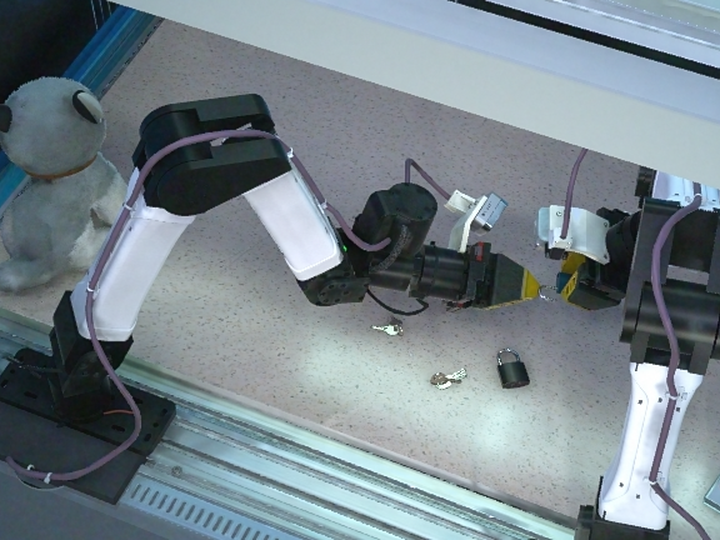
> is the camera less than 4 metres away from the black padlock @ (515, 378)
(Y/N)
Y
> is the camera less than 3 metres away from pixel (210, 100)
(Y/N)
Y
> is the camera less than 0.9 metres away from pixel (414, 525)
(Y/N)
N
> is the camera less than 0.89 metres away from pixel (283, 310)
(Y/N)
N
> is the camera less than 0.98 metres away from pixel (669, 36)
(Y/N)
Y
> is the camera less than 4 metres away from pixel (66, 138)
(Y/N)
Y
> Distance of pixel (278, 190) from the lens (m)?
1.45 metres
